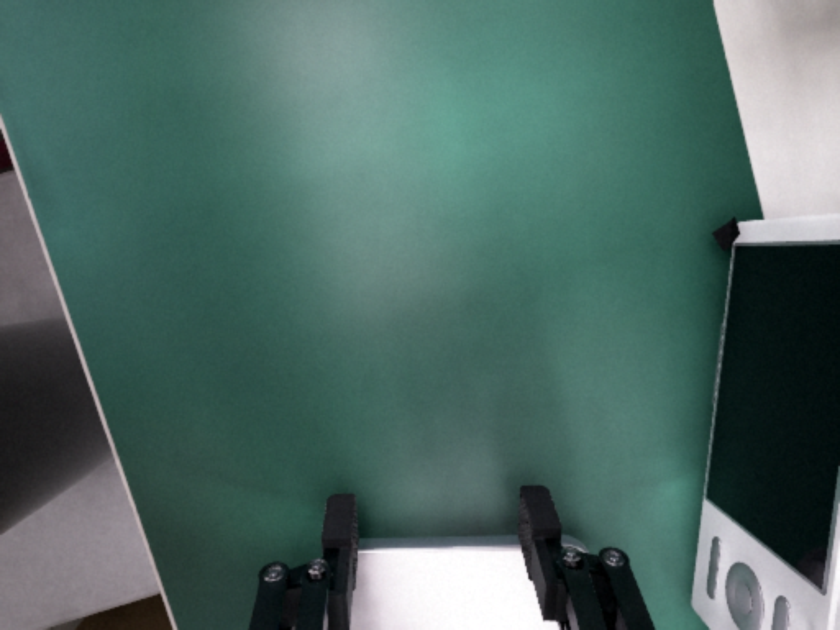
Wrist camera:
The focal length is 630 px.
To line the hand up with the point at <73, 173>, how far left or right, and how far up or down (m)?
Left: 0.101 m, up: 0.092 m

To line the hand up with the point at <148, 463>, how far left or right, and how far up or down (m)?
Left: 0.084 m, up: 0.013 m

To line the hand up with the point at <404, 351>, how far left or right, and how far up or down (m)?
Left: 0.009 m, up: 0.043 m

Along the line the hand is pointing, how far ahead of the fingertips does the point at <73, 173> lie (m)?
0.040 m

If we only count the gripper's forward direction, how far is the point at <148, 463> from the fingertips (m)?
0.014 m

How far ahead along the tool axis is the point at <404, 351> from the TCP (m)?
0.024 m

